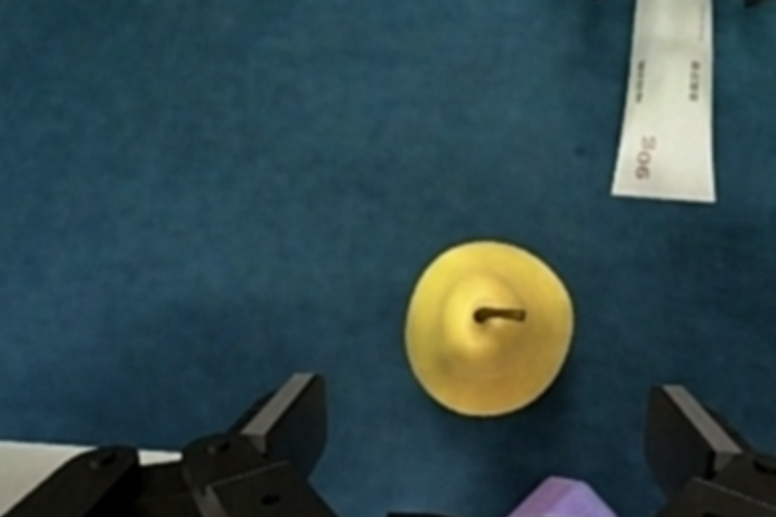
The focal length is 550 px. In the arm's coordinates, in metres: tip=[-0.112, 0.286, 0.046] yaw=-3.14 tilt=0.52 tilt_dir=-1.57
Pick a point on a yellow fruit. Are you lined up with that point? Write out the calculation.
Yellow fruit: at (513, 350)
Going straight down, the gripper lands at: (479, 429)
Gap right in the image ≈ 0.010 m
Gap up in the image ≈ 0.023 m
Image right, in the arm's axes = (cos(yaw), sin(yaw)) = (cos(-3.14), sin(-3.14)) = (-1.000, -0.002)
Image up, in the arm's axes = (-sin(yaw), cos(yaw)) = (0.002, -1.000)
Move = gap right * image right + gap up * image up = 0.010 * (-1.000, -0.002) + 0.023 * (0.002, -1.000) = (-0.010, -0.023) m
Target = tip + move = (-0.112, 0.286) + (-0.010, -0.023) = (-0.122, 0.263) m
Length of the move = sqrt((-0.010)^2 + (-0.023)^2) = 0.025 m
Lined up (within 0.02 m)? 0.025 >= 0.02, so no
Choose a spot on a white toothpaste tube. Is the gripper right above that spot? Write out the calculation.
White toothpaste tube: at (657, 104)
Going straight down, the gripper lands at: (479, 429)
Gap right in the image ≈ 0.093 m
Gap up in the image ≈ 0.180 m
Image right, in the arm's axes = (cos(yaw), sin(yaw)) = (cos(-3.14), sin(-3.14)) = (-1.000, -0.002)
Image up, in the arm's axes = (-sin(yaw), cos(yaw)) = (0.002, -1.000)
Move = gap right * image right + gap up * image up = 0.093 * (-1.000, -0.002) + 0.180 * (0.002, -1.000) = (-0.093, -0.180) m
Target = tip + move = (-0.112, 0.286) + (-0.093, -0.180) = (-0.205, 0.106) m
Length of the move = sqrt((-0.093)^2 + (-0.180)^2) = 0.203 m
Lined up (within 0.02 m)? 0.203 >= 0.02, so no
